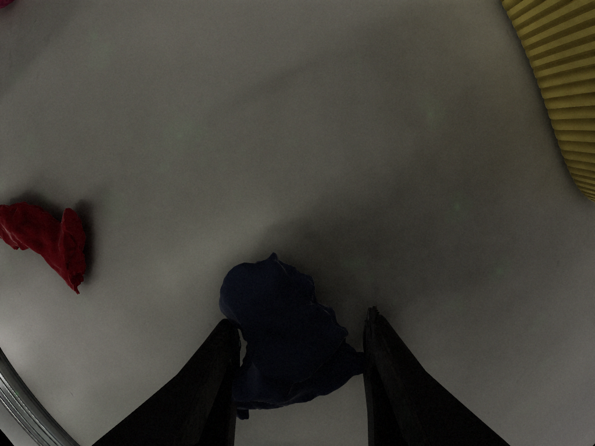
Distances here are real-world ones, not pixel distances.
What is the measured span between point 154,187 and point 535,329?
0.210 meters

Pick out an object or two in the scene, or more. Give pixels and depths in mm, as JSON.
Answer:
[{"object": "red scrap", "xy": [68, 240], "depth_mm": 95}]

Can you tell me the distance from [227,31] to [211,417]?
0.139 meters

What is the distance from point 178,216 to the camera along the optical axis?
104 millimetres

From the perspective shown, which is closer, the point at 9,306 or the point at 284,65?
the point at 284,65

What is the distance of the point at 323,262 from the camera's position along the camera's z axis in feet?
0.351

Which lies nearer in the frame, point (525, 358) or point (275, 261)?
point (275, 261)

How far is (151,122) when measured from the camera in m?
0.096

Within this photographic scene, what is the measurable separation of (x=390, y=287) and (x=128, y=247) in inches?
4.42

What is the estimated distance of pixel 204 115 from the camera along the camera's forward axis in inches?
3.77

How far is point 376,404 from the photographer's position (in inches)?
3.08

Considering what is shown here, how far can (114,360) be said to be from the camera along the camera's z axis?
123 mm

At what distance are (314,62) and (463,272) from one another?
105mm

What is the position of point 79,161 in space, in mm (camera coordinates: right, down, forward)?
(-98, -28, 99)

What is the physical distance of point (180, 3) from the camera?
85mm

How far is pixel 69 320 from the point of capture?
118mm

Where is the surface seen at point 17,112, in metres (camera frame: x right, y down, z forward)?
(-0.156, -0.062, 0.093)

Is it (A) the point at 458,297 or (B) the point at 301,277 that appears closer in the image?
(B) the point at 301,277
